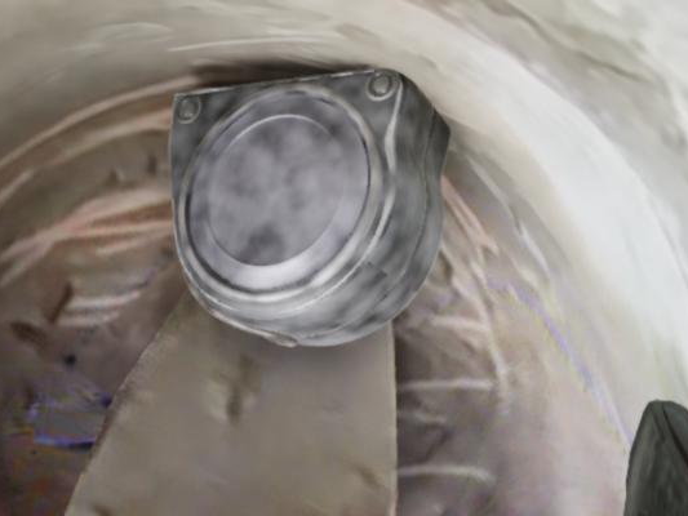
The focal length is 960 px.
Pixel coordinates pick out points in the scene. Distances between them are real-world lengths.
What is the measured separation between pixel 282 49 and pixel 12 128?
79mm

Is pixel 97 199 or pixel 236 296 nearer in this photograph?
pixel 236 296

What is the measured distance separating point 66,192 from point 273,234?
3.54 inches

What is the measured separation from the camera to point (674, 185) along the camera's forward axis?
7.06 inches

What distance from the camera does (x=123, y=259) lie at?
29.8 cm

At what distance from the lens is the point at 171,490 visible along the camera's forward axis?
0.819ft

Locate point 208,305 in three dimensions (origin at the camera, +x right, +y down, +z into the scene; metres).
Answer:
(-0.034, 0.012, 0.244)

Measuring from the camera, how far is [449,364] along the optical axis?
1.011 ft

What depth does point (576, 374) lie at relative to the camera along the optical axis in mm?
263

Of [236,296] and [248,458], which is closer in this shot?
[236,296]

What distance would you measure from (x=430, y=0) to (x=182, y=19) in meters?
0.07

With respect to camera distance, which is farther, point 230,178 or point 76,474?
point 76,474

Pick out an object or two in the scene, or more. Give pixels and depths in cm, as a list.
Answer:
- tape measure [318,158]: 23.4 cm

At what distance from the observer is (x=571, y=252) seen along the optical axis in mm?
242

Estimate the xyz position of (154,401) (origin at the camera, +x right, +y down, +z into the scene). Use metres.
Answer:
(-0.051, 0.039, 0.258)

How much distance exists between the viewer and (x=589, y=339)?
24.9cm

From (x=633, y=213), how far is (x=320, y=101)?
83 mm

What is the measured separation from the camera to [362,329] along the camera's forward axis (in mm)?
245
